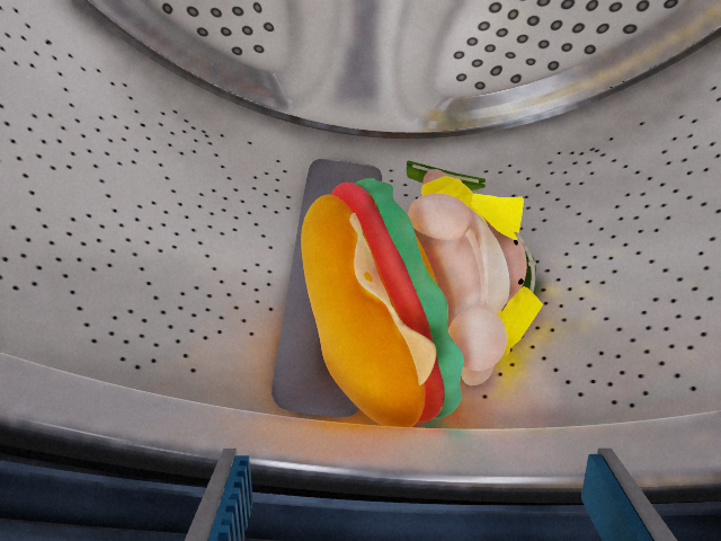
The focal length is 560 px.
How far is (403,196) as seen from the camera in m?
0.438

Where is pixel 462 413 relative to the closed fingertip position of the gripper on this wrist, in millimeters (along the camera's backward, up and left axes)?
(-194, -32, -48)

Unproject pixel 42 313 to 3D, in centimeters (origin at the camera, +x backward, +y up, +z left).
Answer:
(-31.3, -2.4, 17.8)

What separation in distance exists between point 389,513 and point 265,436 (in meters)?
0.064

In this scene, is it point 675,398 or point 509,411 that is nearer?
point 675,398

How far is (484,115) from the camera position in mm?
443

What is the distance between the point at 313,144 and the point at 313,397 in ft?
0.696

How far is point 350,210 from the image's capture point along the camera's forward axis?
30.0 centimetres

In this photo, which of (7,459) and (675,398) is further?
(675,398)

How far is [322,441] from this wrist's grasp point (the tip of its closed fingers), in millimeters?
108

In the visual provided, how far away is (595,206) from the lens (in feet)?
1.237

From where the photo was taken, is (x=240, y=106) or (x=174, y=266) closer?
(x=174, y=266)

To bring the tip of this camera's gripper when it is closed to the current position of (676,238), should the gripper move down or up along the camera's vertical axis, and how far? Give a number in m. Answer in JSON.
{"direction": "up", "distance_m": 0.076}

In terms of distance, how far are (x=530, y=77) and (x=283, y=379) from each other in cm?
28.6

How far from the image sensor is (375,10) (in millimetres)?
340

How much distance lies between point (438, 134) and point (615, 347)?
0.223 m

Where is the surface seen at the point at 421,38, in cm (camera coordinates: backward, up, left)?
(-37.8, 15.6, -4.1)

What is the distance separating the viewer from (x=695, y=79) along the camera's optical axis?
0.364 metres

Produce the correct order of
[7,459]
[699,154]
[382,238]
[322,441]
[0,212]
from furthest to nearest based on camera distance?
[699,154] > [0,212] > [382,238] > [322,441] > [7,459]

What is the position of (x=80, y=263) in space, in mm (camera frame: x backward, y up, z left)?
(-335, 4, 168)

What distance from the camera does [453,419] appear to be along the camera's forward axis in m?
0.348

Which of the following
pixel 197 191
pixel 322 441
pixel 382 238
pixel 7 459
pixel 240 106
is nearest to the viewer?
pixel 7 459

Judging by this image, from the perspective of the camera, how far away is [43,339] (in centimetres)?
30.9

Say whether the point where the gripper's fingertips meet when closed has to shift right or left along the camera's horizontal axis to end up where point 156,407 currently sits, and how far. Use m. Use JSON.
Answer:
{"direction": "left", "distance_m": 0.103}

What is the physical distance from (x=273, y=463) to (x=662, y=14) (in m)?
0.368

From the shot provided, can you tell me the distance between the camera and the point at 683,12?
0.363 metres

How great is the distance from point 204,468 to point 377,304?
112mm
